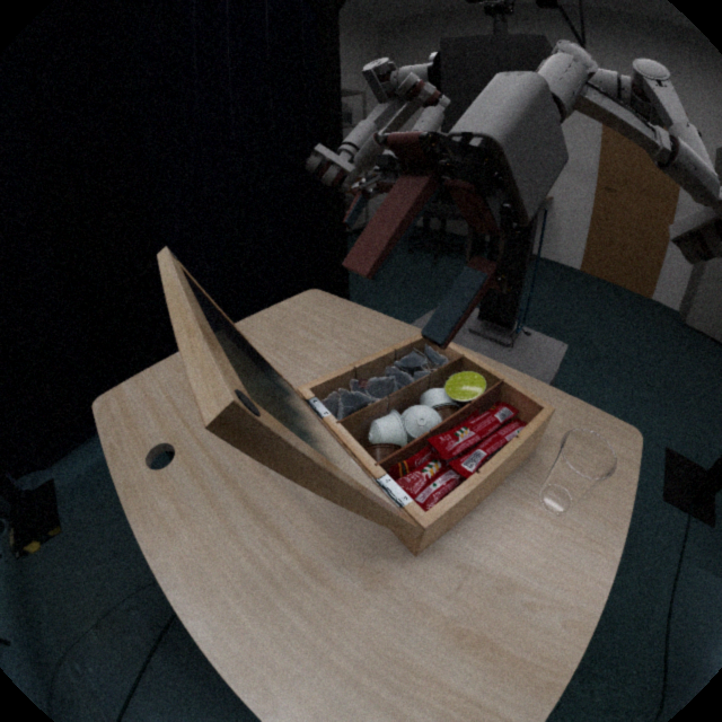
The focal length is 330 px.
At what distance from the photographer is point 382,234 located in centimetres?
14.6

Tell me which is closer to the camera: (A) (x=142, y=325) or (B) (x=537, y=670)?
(B) (x=537, y=670)

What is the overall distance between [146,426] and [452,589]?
481mm

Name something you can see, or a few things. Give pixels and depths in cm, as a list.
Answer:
- sachet (501, 438): 34.4 cm
- capsule (459, 388): 39.8 cm
- light wooden tea box (247, 405): 8.6 cm
- clear plastic cup (581, 465): 30.8 cm

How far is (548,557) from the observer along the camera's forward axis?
26.6 cm

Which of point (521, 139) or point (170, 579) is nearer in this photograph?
point (521, 139)

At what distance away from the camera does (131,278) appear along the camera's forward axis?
1.154m

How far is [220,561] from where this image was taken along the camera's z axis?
0.279 metres

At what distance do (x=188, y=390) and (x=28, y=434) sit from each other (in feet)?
4.373

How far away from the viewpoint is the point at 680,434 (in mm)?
1093

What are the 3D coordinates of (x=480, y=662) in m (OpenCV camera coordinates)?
(0.107, 0.271, 0.190)

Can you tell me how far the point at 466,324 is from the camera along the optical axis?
1214 millimetres

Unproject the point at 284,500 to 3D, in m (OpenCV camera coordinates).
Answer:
(-0.088, 0.161, 0.347)

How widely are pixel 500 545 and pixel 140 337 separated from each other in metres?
1.579

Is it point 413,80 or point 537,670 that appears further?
point 413,80

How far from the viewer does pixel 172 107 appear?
89.6 centimetres

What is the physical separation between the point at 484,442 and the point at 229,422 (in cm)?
31.8

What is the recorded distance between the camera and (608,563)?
0.792ft
